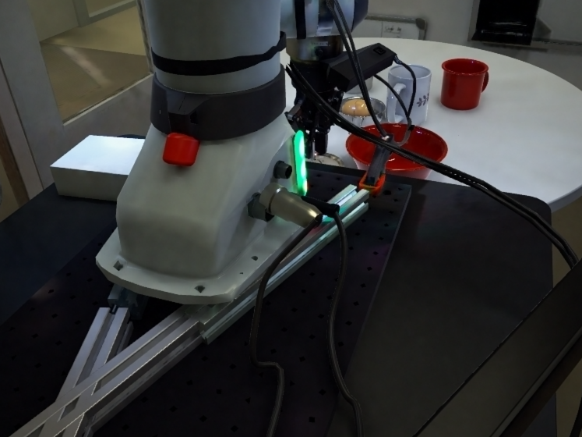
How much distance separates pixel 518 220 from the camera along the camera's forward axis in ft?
2.025

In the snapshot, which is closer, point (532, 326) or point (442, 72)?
point (532, 326)

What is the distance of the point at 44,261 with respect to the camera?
22.91 inches

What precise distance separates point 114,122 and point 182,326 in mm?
2048

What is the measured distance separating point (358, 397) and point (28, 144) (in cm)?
184.6

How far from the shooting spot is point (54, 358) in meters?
0.458

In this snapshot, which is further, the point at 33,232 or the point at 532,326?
the point at 33,232

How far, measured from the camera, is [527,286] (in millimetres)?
530

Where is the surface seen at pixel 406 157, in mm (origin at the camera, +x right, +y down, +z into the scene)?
(115, -61, 549)

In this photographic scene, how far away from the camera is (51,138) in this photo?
2.030 meters

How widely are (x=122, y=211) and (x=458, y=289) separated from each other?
0.319 metres

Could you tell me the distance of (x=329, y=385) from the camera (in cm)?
42.7

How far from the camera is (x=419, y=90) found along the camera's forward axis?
3.397ft

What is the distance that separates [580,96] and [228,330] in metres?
1.029

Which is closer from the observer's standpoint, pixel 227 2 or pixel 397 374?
pixel 227 2

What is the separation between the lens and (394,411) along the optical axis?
16.59 inches

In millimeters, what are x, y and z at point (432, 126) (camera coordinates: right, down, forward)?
(276, -181, 1075)
